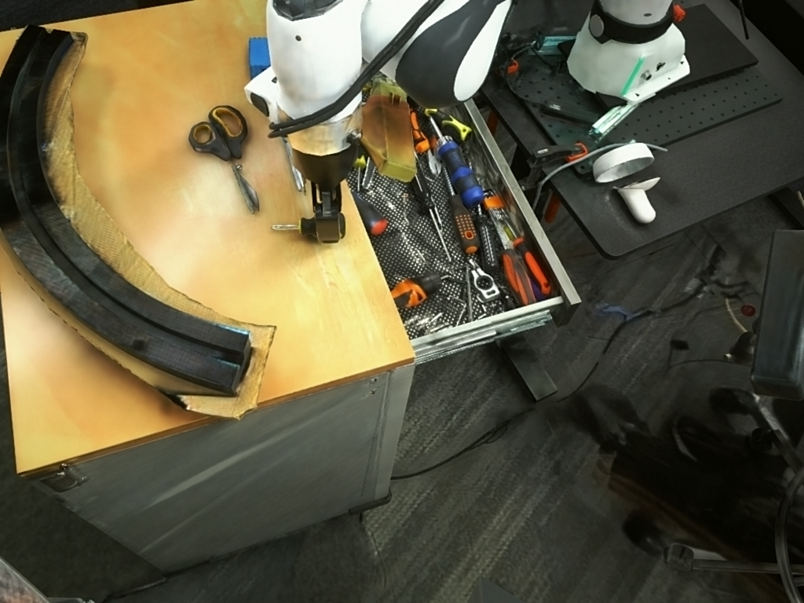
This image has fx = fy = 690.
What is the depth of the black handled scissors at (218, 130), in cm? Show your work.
Physical size ≈ 7.2 cm
Edge pixels: (197, 124), (244, 139)
Size in the image = √((244 - 197)² + (139 - 124)²) = 49 px
Depth = focal length × physical size / size in the image = 690 × 7.2 / 49 = 101.4 cm
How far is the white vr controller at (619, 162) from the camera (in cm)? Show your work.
Physical size ≈ 9.1 cm
Edge pixels: (593, 172), (650, 152)
Size in the image = √((650 - 593)² + (172 - 152)²) = 60 px
Depth = focal length × physical size / size in the image = 690 × 9.1 / 60 = 104.7 cm
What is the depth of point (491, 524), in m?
1.609
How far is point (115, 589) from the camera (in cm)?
148.7
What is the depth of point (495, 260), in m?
1.031
